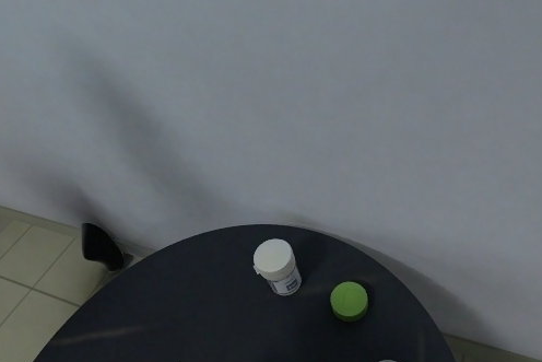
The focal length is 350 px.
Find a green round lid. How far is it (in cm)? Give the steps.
Position in the image: (346, 310)
Opposite edges: (349, 282), (349, 321)
Size in pixels = 321 - 282 = 39 px
Real size ≈ 5.1 cm
Distance = focal length × real size / size in pixels = 350 × 5.1 / 39 = 45.8 cm
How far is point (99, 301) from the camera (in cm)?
54.1
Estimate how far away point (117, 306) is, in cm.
53.1
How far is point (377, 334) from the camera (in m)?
0.457
